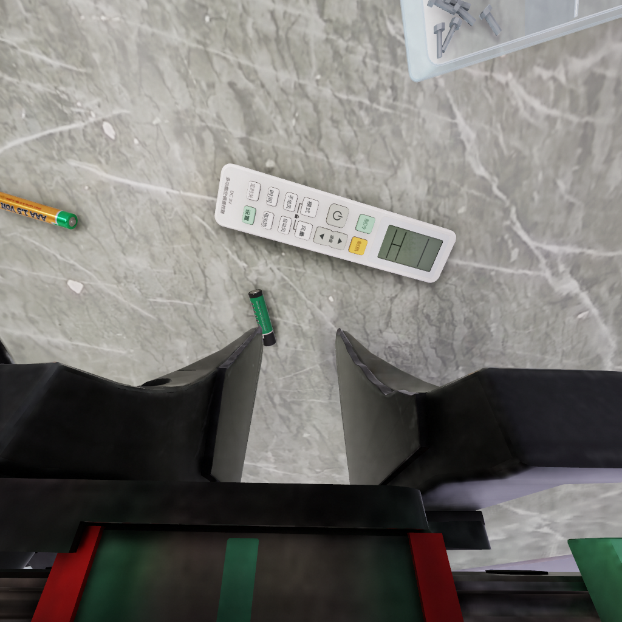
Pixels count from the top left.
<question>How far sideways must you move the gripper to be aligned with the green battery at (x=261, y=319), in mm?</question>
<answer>30 left</answer>
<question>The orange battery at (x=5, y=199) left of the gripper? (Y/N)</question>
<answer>Y.</answer>
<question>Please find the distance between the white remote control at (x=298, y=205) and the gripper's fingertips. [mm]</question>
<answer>77</answer>
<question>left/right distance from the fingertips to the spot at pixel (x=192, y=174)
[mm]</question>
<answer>69 left</answer>
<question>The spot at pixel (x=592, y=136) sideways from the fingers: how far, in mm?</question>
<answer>184 right</answer>
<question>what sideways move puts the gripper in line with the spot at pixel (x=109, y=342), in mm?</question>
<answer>150 left</answer>
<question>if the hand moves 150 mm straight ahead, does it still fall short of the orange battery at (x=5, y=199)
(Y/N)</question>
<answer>N.</answer>
